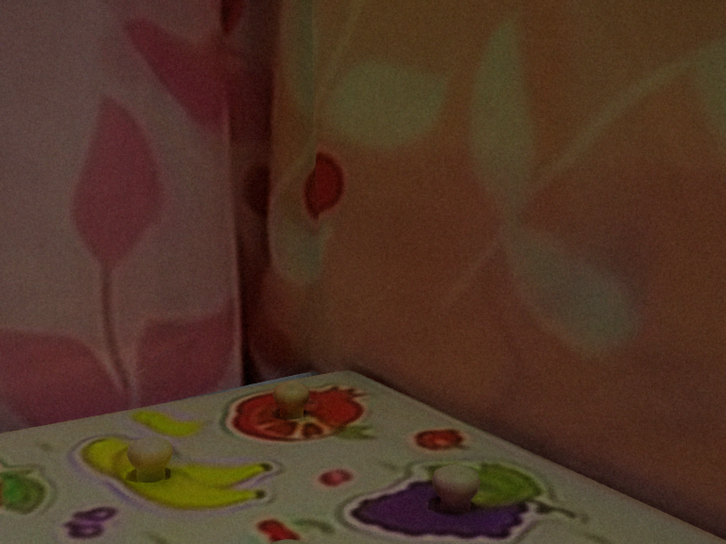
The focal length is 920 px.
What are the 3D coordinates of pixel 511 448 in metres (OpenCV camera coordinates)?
(0.052, 0.061, 0.319)

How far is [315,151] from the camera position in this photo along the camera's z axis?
15.50 inches

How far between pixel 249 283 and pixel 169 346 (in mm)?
50

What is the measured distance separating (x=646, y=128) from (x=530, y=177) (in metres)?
0.048

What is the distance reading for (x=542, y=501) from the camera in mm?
277

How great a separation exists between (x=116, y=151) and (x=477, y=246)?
0.142 metres

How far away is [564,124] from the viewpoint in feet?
0.948

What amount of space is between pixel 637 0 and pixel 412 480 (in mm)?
160

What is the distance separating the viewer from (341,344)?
1.355ft

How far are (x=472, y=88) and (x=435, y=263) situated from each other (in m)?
0.071

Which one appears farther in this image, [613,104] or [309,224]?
[309,224]

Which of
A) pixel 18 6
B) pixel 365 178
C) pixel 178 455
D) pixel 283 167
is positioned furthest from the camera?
pixel 283 167

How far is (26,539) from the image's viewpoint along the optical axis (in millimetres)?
250

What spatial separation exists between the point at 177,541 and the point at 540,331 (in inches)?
5.46

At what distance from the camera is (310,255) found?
0.413 m

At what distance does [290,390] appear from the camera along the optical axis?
0.342 m

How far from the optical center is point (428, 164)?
1.143ft

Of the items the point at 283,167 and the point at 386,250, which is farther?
the point at 283,167

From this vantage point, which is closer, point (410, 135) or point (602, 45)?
point (602, 45)

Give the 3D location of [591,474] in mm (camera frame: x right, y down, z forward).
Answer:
(76, 68, 306)

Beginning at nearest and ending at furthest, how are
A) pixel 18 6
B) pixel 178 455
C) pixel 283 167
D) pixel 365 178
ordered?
pixel 178 455
pixel 18 6
pixel 365 178
pixel 283 167

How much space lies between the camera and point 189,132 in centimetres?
38.5

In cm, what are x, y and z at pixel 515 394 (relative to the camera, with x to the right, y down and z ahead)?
(5.5, 4.4, 33.0)
